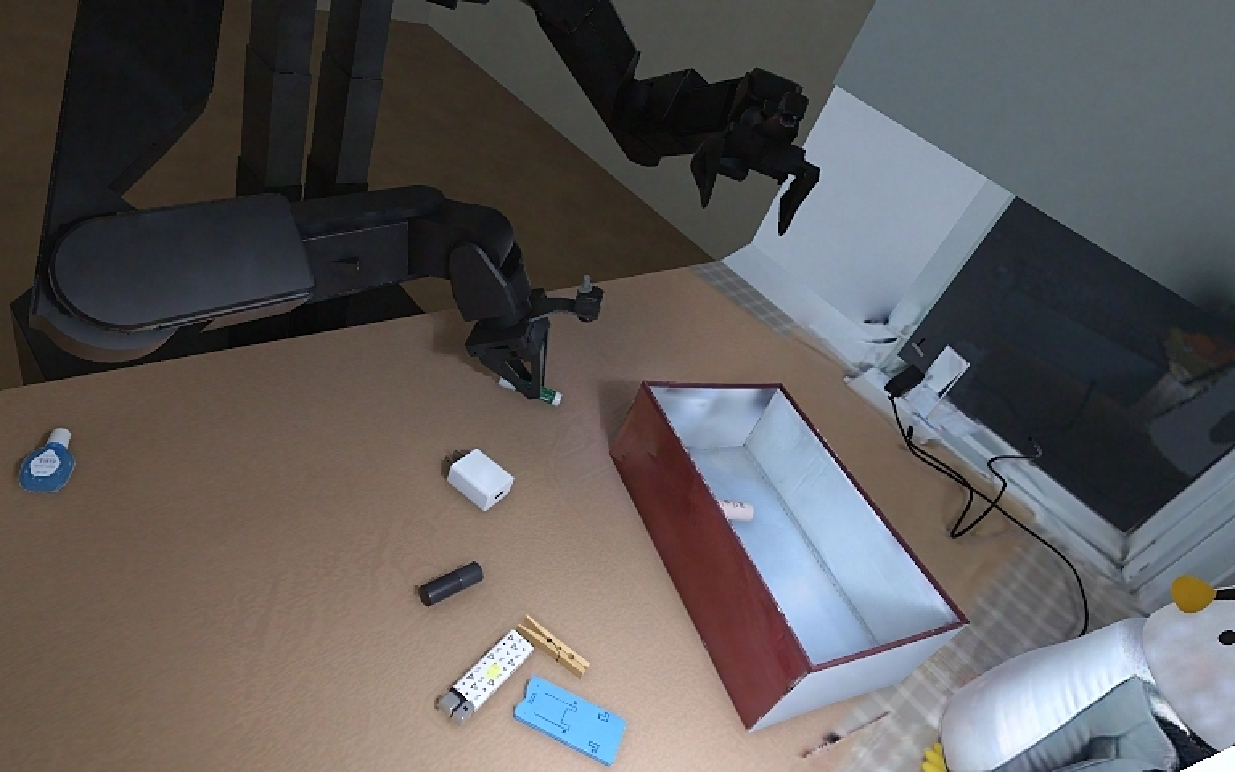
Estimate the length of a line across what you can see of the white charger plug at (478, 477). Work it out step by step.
Actual size ≈ 5.4 cm
Opposite edges: (458, 461), (503, 498)
Size in pixels = √((503 − 458)² + (498 − 461)²) = 58 px
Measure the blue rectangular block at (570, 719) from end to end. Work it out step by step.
Actual size ≈ 7.8 cm
Opposite edges: (524, 696), (618, 744)
Size in pixels = √((618 − 524)² + (744 − 696)²) = 106 px
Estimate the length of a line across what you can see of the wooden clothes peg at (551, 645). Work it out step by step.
Actual size ≈ 5.5 cm
Opposite edges: (529, 628), (585, 672)
Size in pixels = √((585 − 529)² + (672 − 628)²) = 71 px
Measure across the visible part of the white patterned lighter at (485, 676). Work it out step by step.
Actual size ≈ 8.2 cm
Opposite edges: (447, 715), (524, 638)
Size in pixels = √((524 − 447)² + (715 − 638)²) = 109 px
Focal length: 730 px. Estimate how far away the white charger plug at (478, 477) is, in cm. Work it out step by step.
Depth = focal length × actual size ÷ size in pixels = 730 × 5.4 ÷ 58 = 68.0 cm
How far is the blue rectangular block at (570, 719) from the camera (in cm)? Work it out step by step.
Depth = focal length × actual size ÷ size in pixels = 730 × 7.8 ÷ 106 = 53.7 cm
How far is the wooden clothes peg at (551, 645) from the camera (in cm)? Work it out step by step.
Depth = focal length × actual size ÷ size in pixels = 730 × 5.5 ÷ 71 = 56.5 cm
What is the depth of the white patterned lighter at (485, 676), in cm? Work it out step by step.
Depth = focal length × actual size ÷ size in pixels = 730 × 8.2 ÷ 109 = 54.9 cm
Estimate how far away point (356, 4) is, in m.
0.871
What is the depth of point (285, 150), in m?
0.919
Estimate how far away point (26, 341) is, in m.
1.061
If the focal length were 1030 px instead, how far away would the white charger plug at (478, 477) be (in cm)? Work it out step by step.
Depth = focal length × actual size ÷ size in pixels = 1030 × 5.4 ÷ 58 = 95.9 cm
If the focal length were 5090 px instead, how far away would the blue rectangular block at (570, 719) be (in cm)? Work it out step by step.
Depth = focal length × actual size ÷ size in pixels = 5090 × 7.8 ÷ 106 = 374.5 cm
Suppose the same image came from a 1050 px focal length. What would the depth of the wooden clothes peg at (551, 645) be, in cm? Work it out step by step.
Depth = focal length × actual size ÷ size in pixels = 1050 × 5.5 ÷ 71 = 81.3 cm
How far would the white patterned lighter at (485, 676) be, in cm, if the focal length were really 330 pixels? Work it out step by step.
Depth = focal length × actual size ÷ size in pixels = 330 × 8.2 ÷ 109 = 24.8 cm
